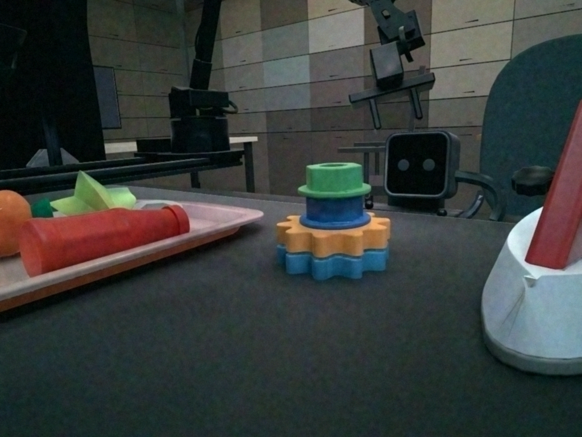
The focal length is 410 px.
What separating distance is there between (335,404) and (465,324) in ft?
0.196

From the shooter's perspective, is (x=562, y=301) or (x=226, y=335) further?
(x=226, y=335)

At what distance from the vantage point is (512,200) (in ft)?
3.590

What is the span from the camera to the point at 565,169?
4.75 inches

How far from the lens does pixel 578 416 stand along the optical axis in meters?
0.092

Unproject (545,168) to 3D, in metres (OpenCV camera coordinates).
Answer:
(0.162, -0.032, 0.262)

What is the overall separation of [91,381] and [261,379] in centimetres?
4.7

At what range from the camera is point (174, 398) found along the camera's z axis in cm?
10.4

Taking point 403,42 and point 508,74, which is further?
point 508,74

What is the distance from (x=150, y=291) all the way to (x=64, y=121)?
0.651 metres

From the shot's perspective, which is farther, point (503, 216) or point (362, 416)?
point (503, 216)

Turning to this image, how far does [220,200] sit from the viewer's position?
390 millimetres

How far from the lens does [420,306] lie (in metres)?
0.150

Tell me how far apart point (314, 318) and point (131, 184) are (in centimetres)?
46.0

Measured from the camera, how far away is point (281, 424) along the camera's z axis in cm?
9.3

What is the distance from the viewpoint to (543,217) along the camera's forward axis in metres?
0.120

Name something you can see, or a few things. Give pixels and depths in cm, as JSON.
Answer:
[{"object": "green toy", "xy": [320, 186], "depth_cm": 18.4}]

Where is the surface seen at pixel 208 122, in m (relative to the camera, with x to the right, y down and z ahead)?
(-0.140, -0.163, 0.700)
